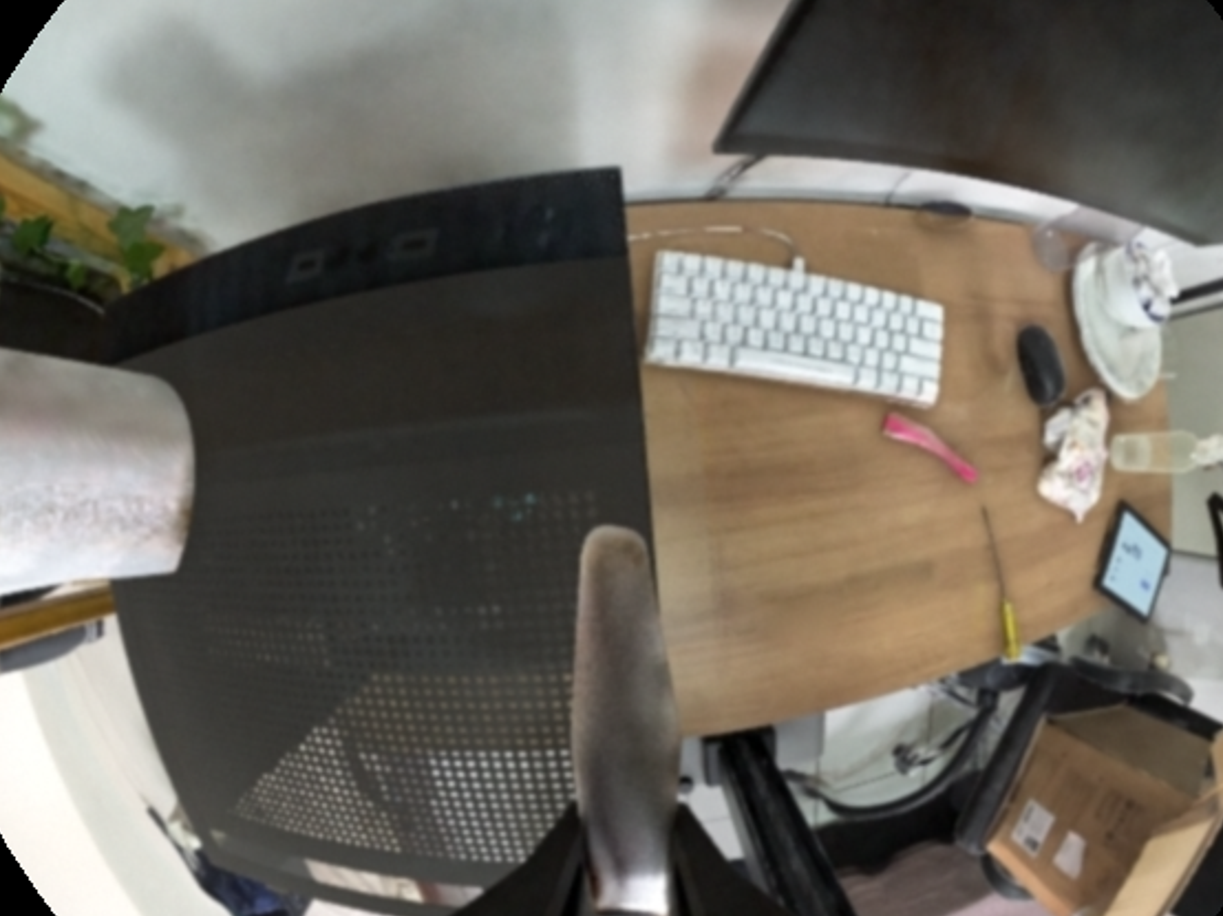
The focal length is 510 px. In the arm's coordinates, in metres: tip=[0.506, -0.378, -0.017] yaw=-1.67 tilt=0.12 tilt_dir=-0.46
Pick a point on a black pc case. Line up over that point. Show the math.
Black pc case: at (177, 314)
Where the gripper would land: (624, 716)
Offset right in the picture: about -0.195 m
Offset up in the picture: about 0.150 m
Picture right, in the arm's axes = (cos(yaw), sin(yaw)) = (cos(-1.67), sin(-1.67)) = (-0.099, -0.995)
Picture up, in the arm's axes = (-sin(yaw), cos(yaw)) = (0.995, -0.099)
Move = offset right * picture right + offset up * picture up = -0.195 * (-0.099, -0.995) + 0.150 * (0.995, -0.099) = (0.169, 0.179) m
Target = tip + move = (0.506, -0.378) + (0.169, 0.179) = (0.675, -0.199) m
Distance to move = sqrt(0.169^2 + 0.179^2) = 0.246 m
Lined up before moving (within 0.02 m)? 0.246 >= 0.02, so no
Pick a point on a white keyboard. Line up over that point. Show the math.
White keyboard: at (692, 296)
Where the gripper would land: (624, 716)
Offset right in the picture: about 0.065 m
Offset up in the picture: about 0.229 m
Picture right, in the arm's axes = (cos(yaw), sin(yaw)) = (cos(-1.67), sin(-1.67)) = (-0.099, -0.995)
Picture up, in the arm's axes = (-sin(yaw), cos(yaw)) = (0.995, -0.099)
Move = offset right * picture right + offset up * picture up = 0.065 * (-0.099, -0.995) + 0.229 * (0.995, -0.099) = (0.221, -0.087) m
Target = tip + move = (0.506, -0.378) + (0.221, -0.087) = (0.727, -0.465) m
Distance to move = sqrt(0.221^2 + (-0.087)^2) = 0.238 m
Lined up before moving (within 0.02 m)? 0.238 >= 0.02, so no
